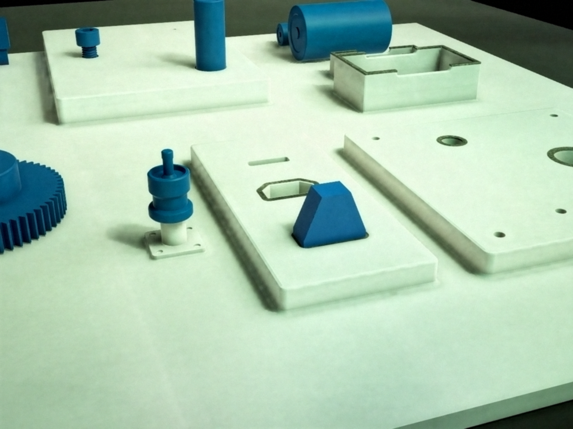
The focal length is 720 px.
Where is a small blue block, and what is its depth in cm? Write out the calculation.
Position in the image: (327, 217)
Edge pixels: (297, 218), (357, 207)
Span in pixels = √((357 - 297)² + (218 - 207)²) = 61 px
True span ≈ 1.9 cm
Distance = focal length × true span / span in pixels = 720 × 1.9 / 61 = 22.4 cm
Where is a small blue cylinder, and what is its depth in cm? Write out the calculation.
Position in the image: (211, 28)
Edge pixels: (194, 36), (225, 34)
Span in pixels = √((225 - 194)² + (36 - 34)²) = 31 px
True span ≈ 1.6 cm
Distance = focal length × true span / span in pixels = 720 × 1.6 / 31 = 37.2 cm
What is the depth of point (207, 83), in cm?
35.8
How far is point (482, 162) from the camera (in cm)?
28.1
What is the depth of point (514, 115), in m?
0.331
